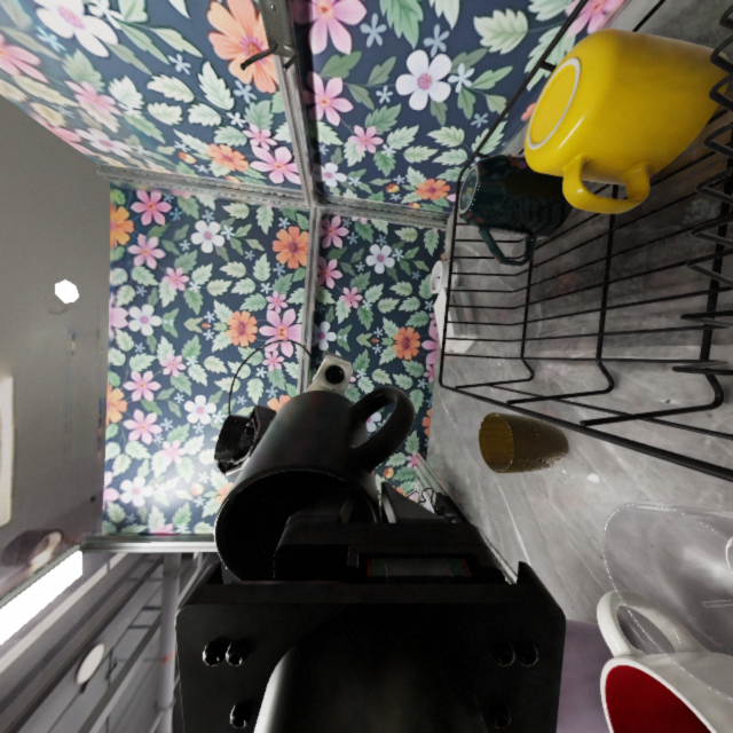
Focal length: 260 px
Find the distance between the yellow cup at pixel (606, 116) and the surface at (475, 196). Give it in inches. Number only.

4.9

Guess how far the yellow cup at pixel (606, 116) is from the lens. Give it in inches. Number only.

7.1

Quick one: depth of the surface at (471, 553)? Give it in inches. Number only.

3.1

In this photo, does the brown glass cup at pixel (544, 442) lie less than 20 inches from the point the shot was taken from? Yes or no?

yes

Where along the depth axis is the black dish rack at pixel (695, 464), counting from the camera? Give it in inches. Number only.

4.6

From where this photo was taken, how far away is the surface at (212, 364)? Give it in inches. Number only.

30.2

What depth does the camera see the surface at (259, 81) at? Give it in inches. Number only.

16.8

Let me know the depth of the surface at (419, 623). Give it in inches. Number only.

2.6

